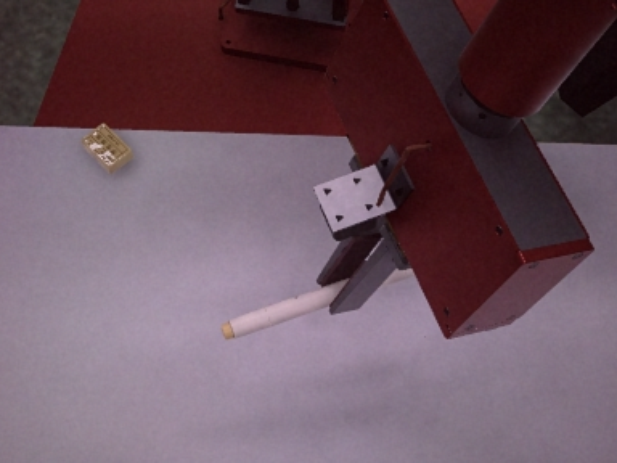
What distance is there between the tan eraser at <118, 150> and the white cylindrical stick at <325, 298>?
A. 22 cm
B. 42 cm
A

How far does the camera sit from point <534, 322>?
A. 68 cm
B. 28 cm
C. 106 cm
D. 44 cm
A

Any idea how far point <494, 187> is from point <212, 277>?
A. 96 cm
B. 30 cm
C. 65 cm
D. 44 cm
B

Estimate how far from the lens the white cylindrical stick at <325, 298> is.
A. 123 cm
B. 41 cm
C. 59 cm
D. 85 cm
C

point <212, 277> or point <174, 26> nearer to camera
A. point <174, 26>
B. point <212, 277>
B

